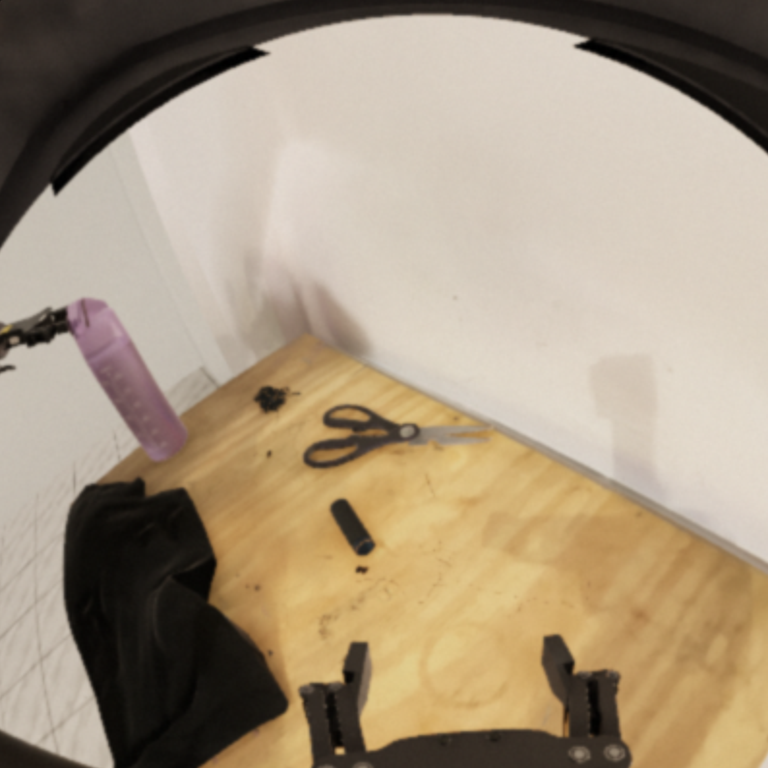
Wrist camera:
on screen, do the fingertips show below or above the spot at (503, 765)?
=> Above.
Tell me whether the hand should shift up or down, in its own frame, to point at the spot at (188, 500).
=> Down.
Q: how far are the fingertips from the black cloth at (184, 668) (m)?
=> Approximately 0.261 metres.
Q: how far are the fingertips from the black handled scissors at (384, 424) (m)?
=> Approximately 0.346 metres.
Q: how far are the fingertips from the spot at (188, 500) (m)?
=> Approximately 0.428 metres.
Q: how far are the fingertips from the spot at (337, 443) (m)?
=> Approximately 0.345 metres.
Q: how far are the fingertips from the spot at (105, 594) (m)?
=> Approximately 0.425 metres.
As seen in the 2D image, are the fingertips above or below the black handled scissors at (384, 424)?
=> Below.
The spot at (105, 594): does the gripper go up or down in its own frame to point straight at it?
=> Down.
